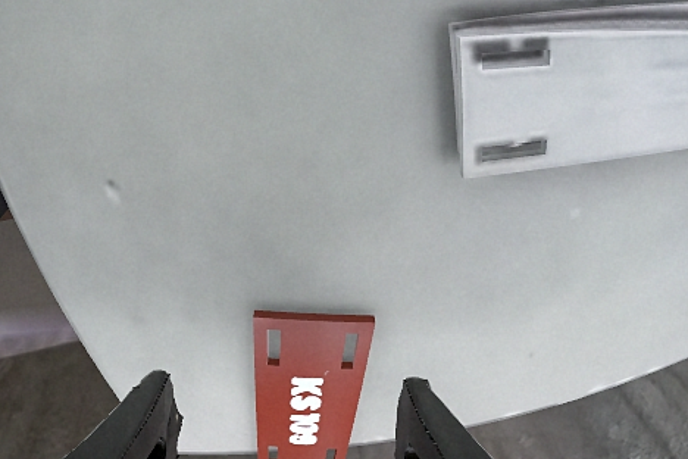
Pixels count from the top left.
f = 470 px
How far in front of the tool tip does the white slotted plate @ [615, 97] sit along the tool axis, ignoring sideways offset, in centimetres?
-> 1.0 centimetres
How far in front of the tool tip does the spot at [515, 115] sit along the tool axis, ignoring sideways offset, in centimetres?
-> 1.1 centimetres
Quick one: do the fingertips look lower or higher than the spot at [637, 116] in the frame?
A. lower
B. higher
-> A
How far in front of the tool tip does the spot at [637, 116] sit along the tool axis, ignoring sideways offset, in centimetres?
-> 1.0 centimetres
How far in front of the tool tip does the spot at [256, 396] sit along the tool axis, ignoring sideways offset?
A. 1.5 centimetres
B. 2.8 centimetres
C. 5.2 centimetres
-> A
